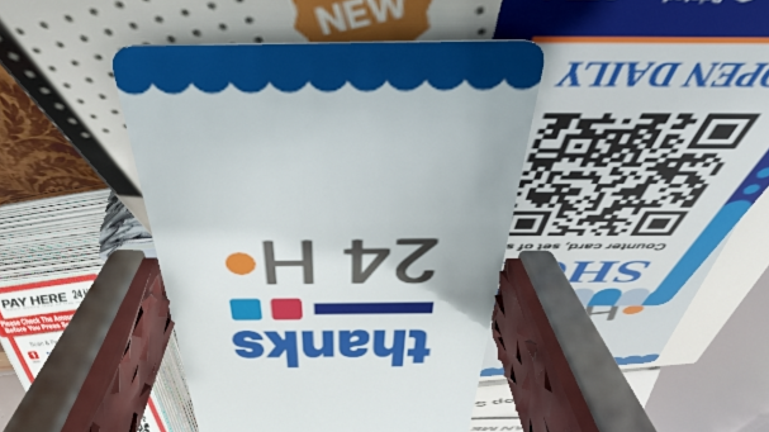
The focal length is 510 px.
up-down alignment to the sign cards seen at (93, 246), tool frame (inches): 6.8 down
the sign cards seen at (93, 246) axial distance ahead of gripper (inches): 8.4
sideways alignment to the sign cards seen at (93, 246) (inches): 6.6 to the left
